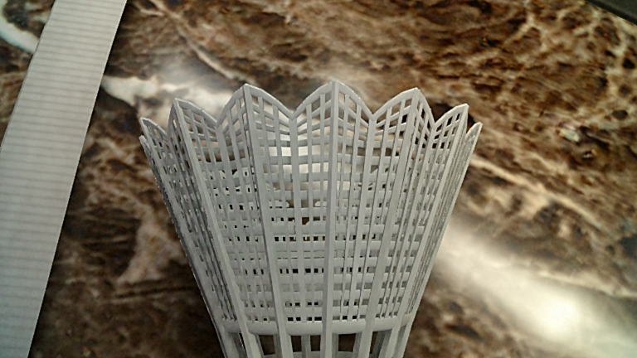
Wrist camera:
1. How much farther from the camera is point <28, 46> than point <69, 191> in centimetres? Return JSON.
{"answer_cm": 2.3}
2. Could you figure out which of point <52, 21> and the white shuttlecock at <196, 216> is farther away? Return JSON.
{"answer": "point <52, 21>"}
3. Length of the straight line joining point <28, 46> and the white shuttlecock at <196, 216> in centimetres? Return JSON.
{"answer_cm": 9.5}
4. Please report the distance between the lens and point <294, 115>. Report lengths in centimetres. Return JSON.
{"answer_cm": 7.3}
